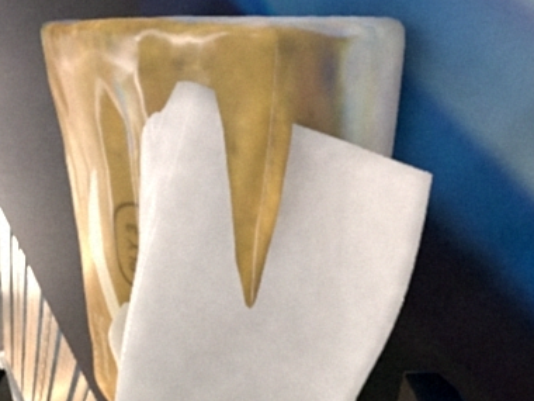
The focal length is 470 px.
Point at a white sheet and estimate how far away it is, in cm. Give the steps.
Location: (249, 379)
Endpoints: (128, 310), (355, 398)
Apparent span = √((355 − 128)² + (398 − 310)²) = 243 px
Physical span ≈ 5.3 cm
Distance = focal length × physical span / apparent span = 470 × 5.3 / 243 = 10.3 cm
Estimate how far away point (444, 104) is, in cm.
10.0
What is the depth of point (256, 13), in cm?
13.4
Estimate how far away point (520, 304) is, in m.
0.100
